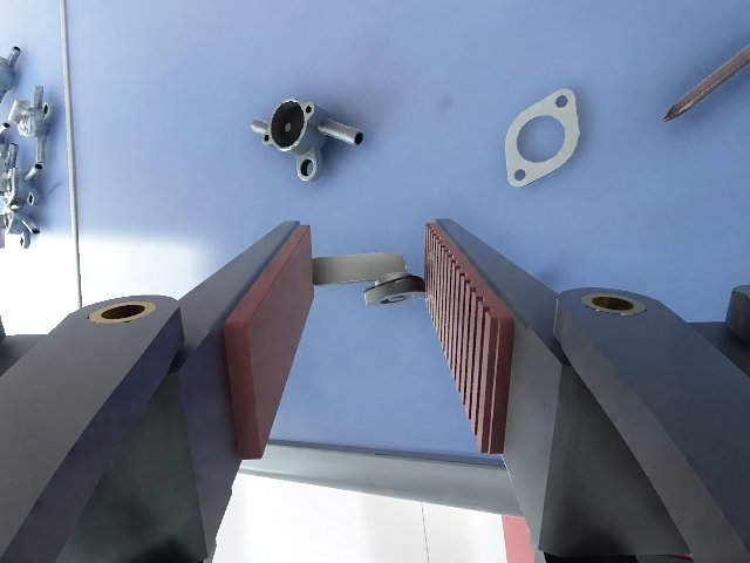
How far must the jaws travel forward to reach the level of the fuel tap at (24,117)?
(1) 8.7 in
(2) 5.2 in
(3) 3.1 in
1
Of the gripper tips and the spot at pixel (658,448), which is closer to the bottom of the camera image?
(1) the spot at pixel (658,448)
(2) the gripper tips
1
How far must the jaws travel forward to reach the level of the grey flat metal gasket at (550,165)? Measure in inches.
0.5 in
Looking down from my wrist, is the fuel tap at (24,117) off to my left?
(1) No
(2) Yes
2
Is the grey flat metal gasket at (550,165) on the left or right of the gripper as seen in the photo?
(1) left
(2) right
2
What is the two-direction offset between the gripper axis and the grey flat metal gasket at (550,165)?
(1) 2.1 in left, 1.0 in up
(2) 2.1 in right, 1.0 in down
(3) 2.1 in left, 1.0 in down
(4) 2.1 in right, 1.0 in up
4
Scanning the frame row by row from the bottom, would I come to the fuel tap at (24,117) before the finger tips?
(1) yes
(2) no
2
